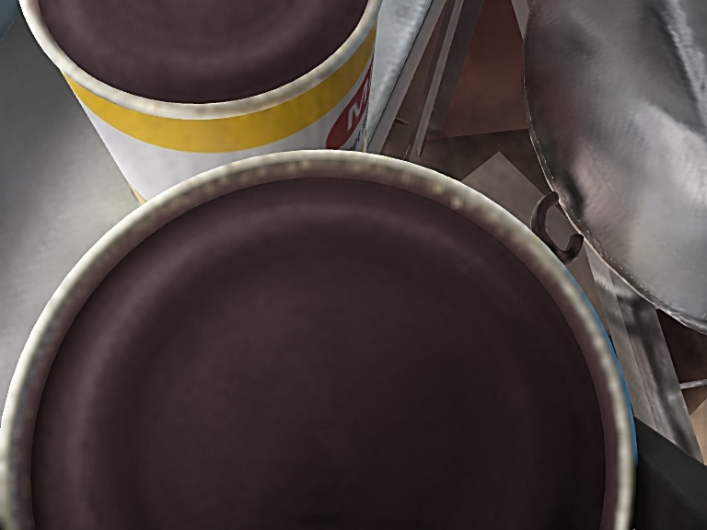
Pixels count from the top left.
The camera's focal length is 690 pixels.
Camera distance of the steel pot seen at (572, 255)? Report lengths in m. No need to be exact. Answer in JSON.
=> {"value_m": 0.39}
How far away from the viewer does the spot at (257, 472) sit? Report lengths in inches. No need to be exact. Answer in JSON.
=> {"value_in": 3}
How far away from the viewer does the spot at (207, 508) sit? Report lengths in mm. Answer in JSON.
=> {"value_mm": 80}
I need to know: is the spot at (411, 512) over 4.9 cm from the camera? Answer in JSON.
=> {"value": true}
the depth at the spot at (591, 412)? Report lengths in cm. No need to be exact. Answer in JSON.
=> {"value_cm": 9}
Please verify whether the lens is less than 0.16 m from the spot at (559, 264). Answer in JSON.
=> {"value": true}
